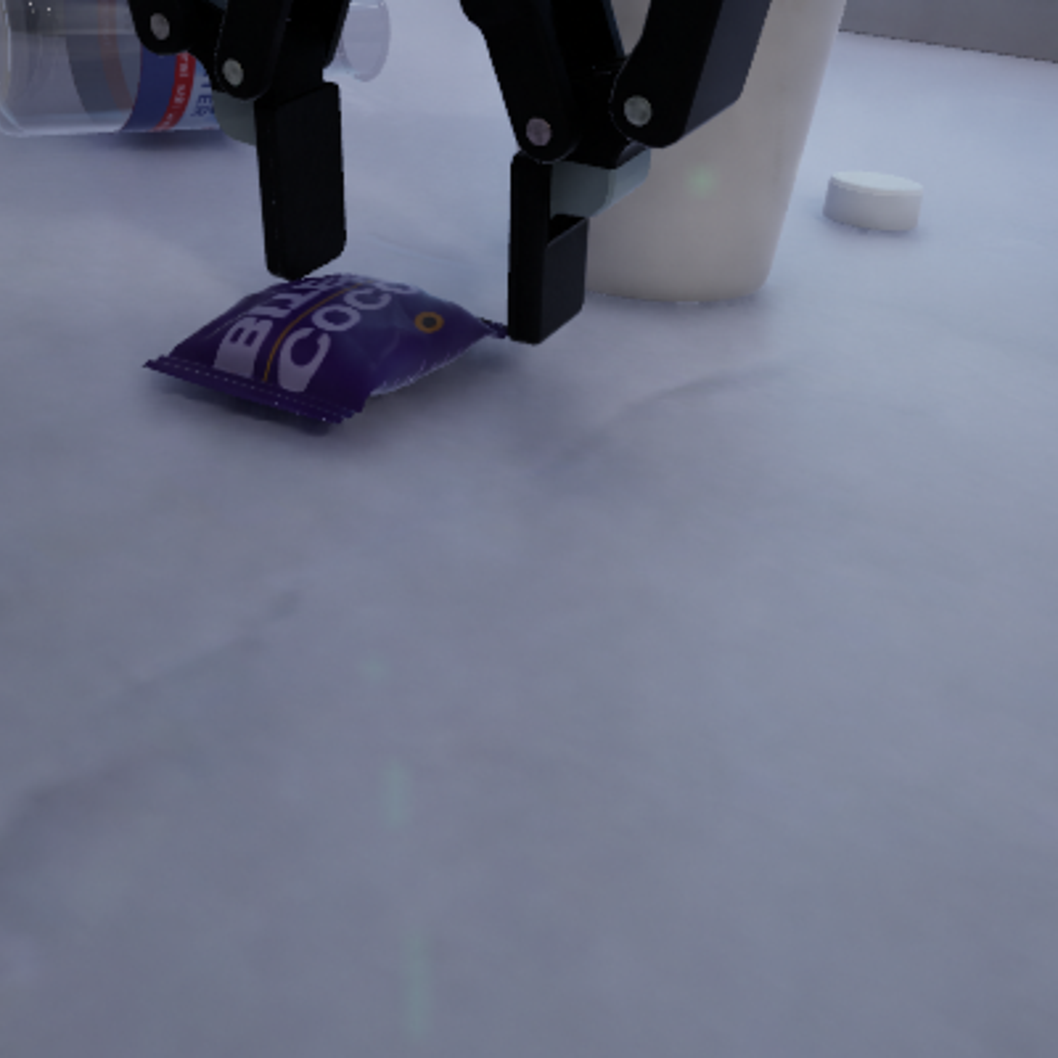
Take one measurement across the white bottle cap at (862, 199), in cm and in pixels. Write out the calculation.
Physical size ≈ 2.8 cm
Opposite edges: (825, 193), (919, 208)
Size in the image = √((919 − 825)² + (208 − 193)²) = 95 px
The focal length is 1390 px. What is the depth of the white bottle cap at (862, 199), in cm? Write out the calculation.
Distance = focal length × physical size / size in the image = 1390 × 2.8 / 95 = 41.0 cm
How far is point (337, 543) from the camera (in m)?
0.21
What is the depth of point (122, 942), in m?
0.13
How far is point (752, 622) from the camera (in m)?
0.20
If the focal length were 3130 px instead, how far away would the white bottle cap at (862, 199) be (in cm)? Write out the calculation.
Distance = focal length × physical size / size in the image = 3130 × 2.8 / 95 = 92.3 cm
